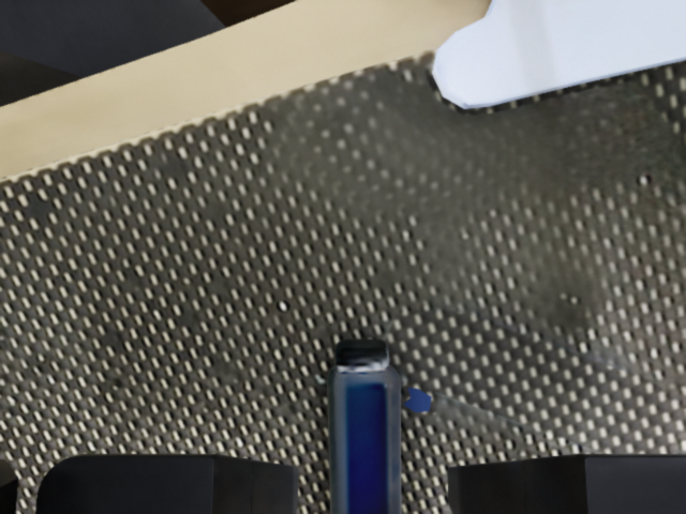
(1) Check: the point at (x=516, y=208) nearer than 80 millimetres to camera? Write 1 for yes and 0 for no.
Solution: 0
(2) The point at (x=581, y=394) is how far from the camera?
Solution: Around 180 millimetres
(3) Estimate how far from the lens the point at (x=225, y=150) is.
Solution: Around 167 millimetres
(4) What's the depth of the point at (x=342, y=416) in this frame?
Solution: Around 171 millimetres
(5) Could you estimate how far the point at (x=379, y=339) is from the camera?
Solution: Around 173 millimetres
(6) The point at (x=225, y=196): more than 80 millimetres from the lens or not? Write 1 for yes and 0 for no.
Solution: 1
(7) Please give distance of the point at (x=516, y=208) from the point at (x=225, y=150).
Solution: Around 111 millimetres
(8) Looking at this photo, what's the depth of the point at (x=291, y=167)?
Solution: Around 167 millimetres
